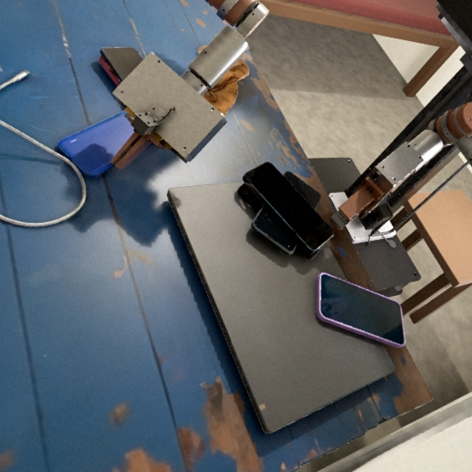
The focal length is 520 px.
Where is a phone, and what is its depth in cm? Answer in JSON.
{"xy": [350, 310], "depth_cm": 79.9}
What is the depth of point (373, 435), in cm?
158.9
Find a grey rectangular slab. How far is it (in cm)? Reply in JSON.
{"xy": [261, 290], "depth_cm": 75.0}
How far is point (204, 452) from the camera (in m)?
0.594
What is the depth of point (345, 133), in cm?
258.3
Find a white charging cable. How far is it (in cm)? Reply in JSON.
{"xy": [28, 137], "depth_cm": 71.6}
